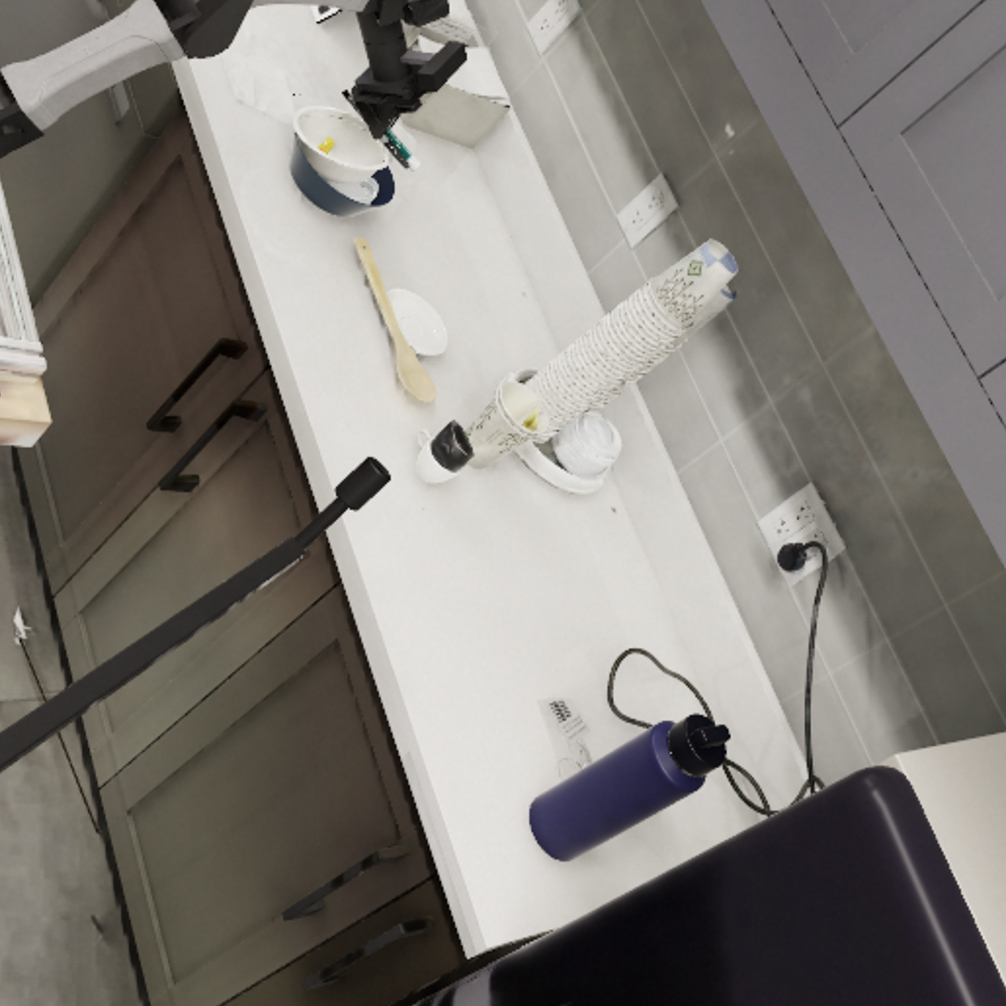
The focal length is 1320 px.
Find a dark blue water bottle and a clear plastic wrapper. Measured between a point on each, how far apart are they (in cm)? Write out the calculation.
Dark blue water bottle: at (649, 764), depth: about 151.3 cm
Clear plastic wrapper: at (571, 754), depth: about 172.7 cm
Gap across the image: about 10.4 cm
Depth gap = 172.7 - 151.3 = 21.4 cm
Straight-line distance = sqrt(gap across the image^2 + depth gap^2) = sqrt(10.4^2 + 21.4^2) = 23.8 cm
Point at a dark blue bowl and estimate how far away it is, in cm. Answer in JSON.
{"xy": [342, 204], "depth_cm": 196.6}
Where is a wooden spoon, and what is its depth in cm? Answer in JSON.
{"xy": [420, 379], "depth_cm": 190.7}
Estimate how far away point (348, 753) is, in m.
1.702
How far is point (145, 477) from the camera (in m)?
2.030
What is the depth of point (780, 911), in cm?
123.2
